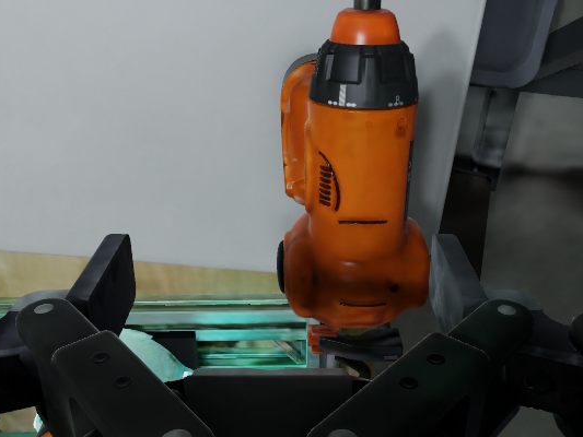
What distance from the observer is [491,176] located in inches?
55.65

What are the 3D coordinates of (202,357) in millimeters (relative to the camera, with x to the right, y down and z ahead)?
(-107, 168, 761)

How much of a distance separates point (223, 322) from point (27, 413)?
308 millimetres

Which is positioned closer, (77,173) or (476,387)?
(476,387)

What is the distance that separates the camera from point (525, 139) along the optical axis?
143.9cm

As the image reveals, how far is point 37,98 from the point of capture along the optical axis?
51.4 centimetres

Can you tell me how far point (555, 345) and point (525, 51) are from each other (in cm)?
108.7

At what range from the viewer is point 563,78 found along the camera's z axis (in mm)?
1327

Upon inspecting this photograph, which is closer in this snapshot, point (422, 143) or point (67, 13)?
point (67, 13)

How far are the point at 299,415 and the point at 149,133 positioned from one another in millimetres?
447

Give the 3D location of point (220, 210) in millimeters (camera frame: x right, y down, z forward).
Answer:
(-63, -7, 556)

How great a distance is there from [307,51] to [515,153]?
107.8 cm

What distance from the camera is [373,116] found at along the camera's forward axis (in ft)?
0.882

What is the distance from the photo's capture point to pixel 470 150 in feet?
4.750

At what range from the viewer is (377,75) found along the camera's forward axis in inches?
10.42

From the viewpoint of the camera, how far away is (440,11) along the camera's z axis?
49.1 centimetres

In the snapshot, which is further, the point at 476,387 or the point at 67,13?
the point at 67,13
